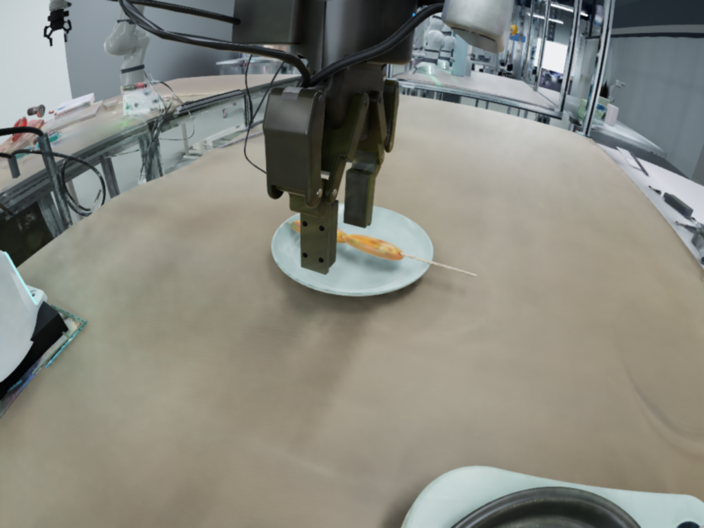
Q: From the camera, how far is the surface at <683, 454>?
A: 0.198 meters
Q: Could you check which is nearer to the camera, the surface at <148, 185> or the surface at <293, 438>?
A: the surface at <293, 438>
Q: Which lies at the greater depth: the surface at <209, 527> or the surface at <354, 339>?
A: the surface at <354, 339>
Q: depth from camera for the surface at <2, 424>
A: 0.194 meters
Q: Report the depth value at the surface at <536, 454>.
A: 0.231 meters
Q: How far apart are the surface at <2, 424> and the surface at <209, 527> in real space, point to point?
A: 0.249 meters
